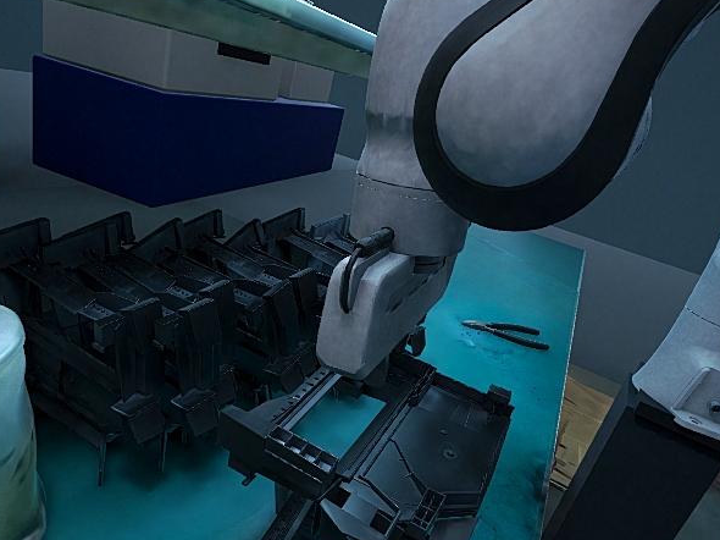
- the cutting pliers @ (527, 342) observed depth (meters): 0.877
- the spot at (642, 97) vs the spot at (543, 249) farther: spot at (543, 249)
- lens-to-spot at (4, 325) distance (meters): 0.311
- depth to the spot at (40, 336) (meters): 0.443
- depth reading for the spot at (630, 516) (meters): 0.805
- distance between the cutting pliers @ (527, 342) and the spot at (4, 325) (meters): 0.763
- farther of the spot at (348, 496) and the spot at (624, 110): spot at (348, 496)
